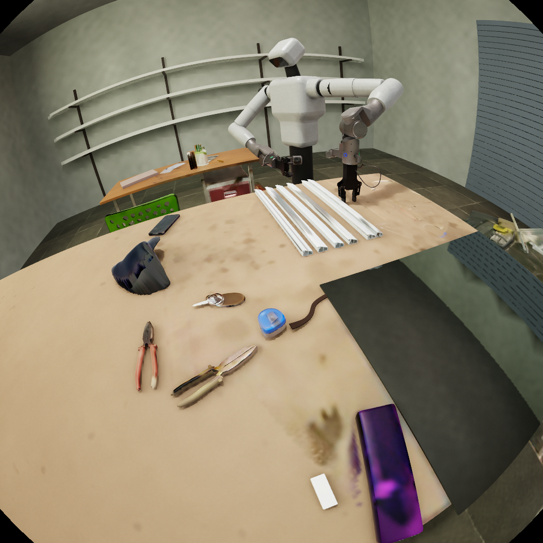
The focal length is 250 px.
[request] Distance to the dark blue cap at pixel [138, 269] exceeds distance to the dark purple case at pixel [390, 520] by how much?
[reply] approximately 39.4 cm
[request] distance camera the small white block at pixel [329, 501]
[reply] approximately 21.2 cm
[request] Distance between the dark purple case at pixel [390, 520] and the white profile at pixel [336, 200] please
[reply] approximately 86.9 cm
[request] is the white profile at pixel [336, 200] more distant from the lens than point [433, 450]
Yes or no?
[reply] yes
